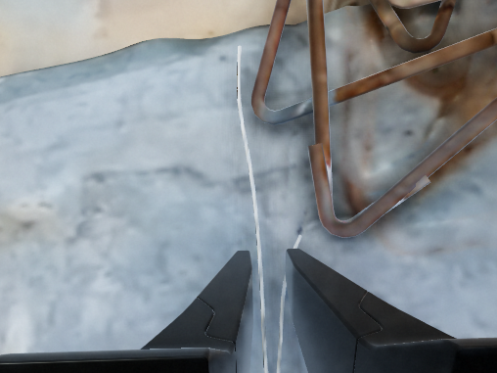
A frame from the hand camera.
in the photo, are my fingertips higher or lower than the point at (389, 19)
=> lower
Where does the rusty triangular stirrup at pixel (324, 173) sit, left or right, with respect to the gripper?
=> right
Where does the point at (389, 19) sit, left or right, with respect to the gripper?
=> right
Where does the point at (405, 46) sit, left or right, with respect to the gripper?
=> right
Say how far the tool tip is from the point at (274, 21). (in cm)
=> roughly 9.2 cm
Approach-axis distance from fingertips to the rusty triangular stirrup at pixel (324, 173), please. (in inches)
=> roughly 1.0 in
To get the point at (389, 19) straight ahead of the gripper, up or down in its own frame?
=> up
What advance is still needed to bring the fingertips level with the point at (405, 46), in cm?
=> roughly 4.8 cm
